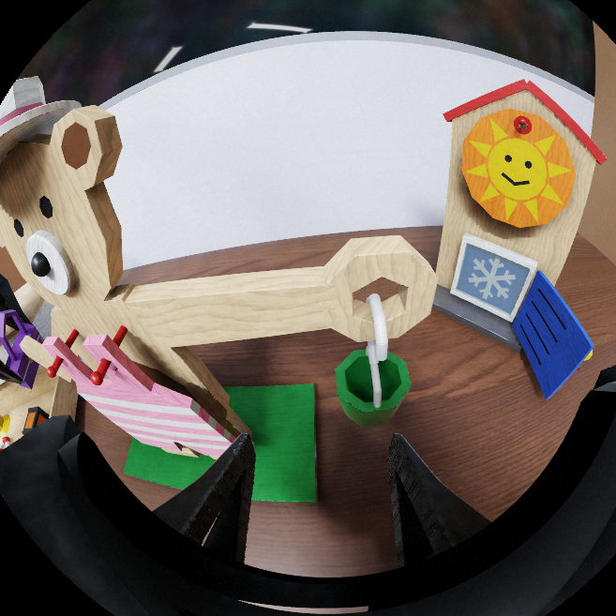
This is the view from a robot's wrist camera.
* **lateral gap from the fingertips to the swimsuit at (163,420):** Left: 9.7 centimetres
* **end effector approach distance the handbag:** 5.9 centimetres
* **Wrist image vertical direction from the gripper's centerline for the sun at (515,165):** Up
* **measured fingertip distance to the bucket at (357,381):** 7.0 centimetres
